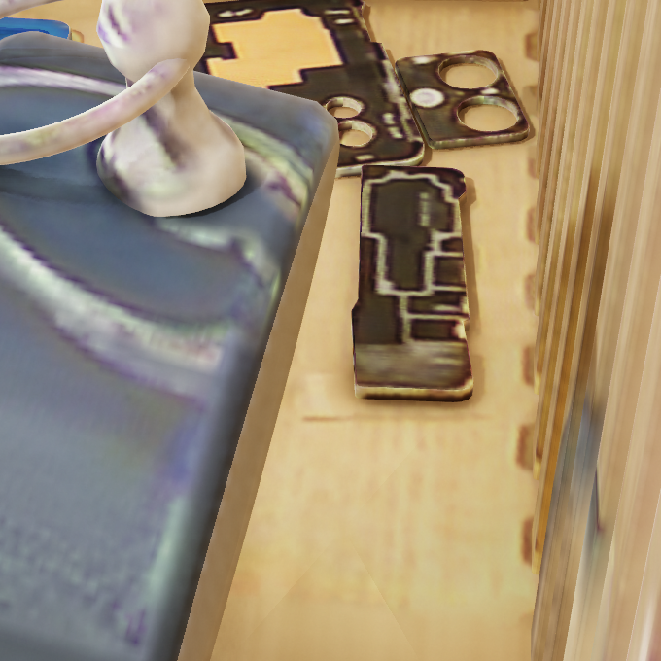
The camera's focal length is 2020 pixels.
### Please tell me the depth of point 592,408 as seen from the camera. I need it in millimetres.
About 259 mm

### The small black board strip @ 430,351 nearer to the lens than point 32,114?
No

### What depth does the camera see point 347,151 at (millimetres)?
About 435 mm

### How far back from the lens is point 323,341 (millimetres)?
About 391 mm

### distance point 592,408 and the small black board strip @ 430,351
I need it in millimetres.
About 126 mm

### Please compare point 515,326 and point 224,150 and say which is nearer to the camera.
Point 224,150

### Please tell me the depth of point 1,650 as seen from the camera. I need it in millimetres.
About 209 mm

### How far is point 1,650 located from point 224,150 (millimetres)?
About 59 mm

